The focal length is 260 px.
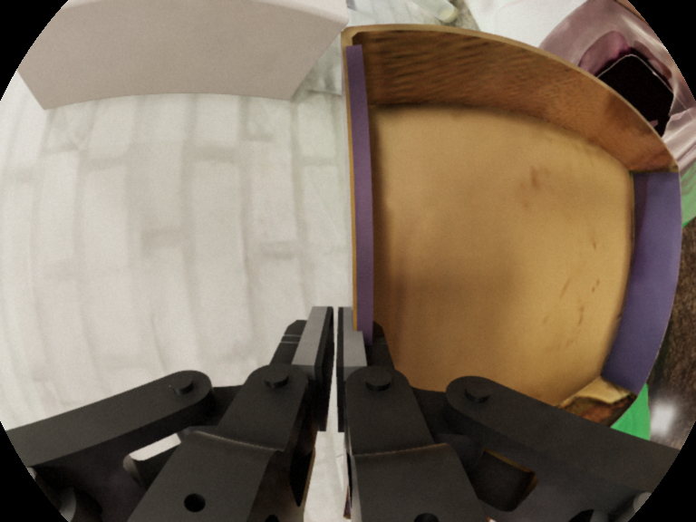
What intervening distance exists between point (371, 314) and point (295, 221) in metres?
0.213

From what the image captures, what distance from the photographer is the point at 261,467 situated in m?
0.022

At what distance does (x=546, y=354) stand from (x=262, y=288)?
243mm

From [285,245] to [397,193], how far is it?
6.67 inches

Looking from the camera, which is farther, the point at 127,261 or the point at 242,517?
the point at 127,261

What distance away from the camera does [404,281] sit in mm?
118

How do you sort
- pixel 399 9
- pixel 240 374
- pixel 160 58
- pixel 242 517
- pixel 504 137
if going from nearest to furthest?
pixel 242 517 → pixel 504 137 → pixel 160 58 → pixel 240 374 → pixel 399 9

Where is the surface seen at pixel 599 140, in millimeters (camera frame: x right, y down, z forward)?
(172, -82, 108)

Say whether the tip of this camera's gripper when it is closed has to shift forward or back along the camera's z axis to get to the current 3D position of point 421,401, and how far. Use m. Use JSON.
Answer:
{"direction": "back", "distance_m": 0.039}

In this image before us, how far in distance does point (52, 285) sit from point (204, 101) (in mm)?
237

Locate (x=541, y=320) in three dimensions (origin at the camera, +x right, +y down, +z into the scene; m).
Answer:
(0.117, 0.036, 0.127)

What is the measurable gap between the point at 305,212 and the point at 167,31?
22.3cm

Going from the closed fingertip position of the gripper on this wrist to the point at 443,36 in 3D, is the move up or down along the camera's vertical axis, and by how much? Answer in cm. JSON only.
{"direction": "up", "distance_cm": 9.9}

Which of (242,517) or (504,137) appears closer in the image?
(242,517)

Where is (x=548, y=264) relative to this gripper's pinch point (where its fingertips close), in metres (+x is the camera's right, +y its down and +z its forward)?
(0.121, -0.025, 0.038)

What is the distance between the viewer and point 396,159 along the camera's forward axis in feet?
0.361

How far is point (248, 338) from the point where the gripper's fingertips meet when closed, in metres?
0.182

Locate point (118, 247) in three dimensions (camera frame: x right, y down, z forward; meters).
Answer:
(-0.203, -0.012, 0.171)

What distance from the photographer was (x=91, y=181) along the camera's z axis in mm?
153

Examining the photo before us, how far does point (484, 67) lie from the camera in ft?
0.249

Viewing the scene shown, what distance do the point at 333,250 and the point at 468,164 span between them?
0.193 meters

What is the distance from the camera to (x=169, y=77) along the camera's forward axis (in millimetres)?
166

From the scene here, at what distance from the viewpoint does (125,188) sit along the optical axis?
6.84 inches

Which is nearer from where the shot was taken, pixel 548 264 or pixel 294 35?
pixel 548 264

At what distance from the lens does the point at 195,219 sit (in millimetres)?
212

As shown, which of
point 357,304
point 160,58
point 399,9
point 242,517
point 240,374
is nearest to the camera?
point 242,517

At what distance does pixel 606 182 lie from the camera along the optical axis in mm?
118
